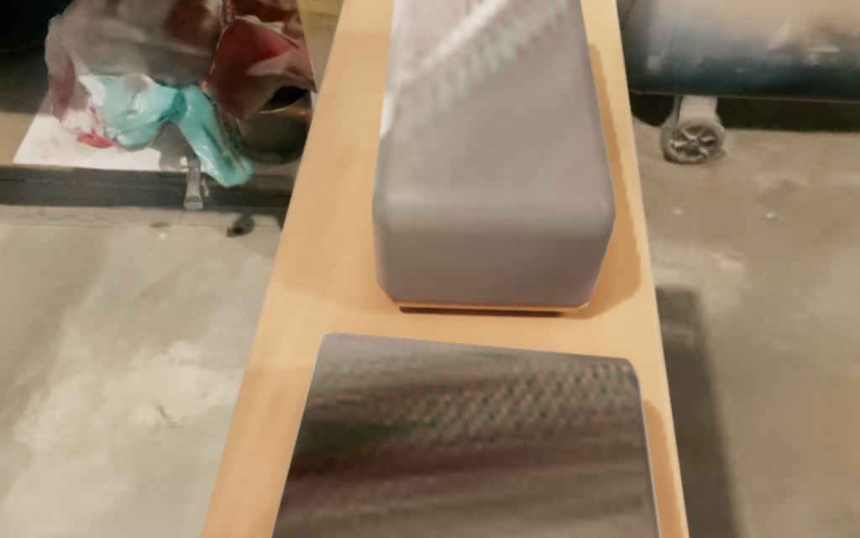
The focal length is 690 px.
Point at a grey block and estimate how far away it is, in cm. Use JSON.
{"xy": [527, 177], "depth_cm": 19.6}
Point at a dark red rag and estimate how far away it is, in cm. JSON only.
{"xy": [258, 52], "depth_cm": 107.2}
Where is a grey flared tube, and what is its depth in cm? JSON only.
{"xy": [194, 191], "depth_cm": 112.7}
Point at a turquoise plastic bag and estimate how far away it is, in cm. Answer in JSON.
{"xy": [228, 170], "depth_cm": 106.4}
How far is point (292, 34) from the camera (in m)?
1.233
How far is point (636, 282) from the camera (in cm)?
23.9
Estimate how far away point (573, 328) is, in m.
0.228
